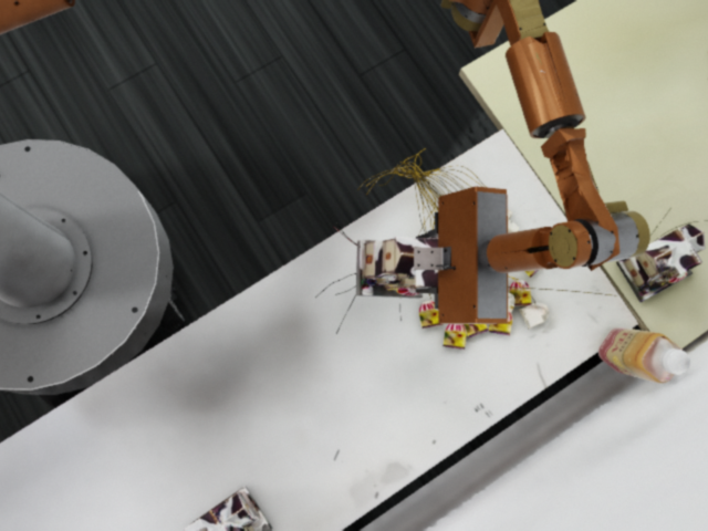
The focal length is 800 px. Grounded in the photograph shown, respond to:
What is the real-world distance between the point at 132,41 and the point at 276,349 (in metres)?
1.287

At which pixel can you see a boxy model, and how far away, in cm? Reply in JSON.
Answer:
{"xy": [659, 256], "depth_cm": 118.8}

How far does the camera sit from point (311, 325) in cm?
128.1

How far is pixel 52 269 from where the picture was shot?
159.1 centimetres

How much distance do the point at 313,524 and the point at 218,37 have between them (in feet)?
4.795

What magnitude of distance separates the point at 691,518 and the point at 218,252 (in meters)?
1.626

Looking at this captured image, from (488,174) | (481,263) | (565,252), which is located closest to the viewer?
(565,252)

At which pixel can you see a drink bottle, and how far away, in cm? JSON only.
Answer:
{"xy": [633, 346], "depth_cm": 117.4}

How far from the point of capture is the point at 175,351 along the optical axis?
4.163 ft

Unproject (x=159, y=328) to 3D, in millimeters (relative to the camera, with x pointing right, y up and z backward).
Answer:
(-489, -157, -2026)

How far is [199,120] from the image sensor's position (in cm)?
215.3

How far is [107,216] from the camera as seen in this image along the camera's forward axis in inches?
67.94

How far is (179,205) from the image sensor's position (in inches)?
82.64

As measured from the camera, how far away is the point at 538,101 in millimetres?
804

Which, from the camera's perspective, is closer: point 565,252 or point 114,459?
point 565,252

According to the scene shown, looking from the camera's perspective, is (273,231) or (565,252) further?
(273,231)

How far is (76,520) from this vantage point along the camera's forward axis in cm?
121.0

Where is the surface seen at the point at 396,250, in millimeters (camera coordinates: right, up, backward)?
(54, 19, -1009)

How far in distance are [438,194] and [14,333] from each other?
0.944 m
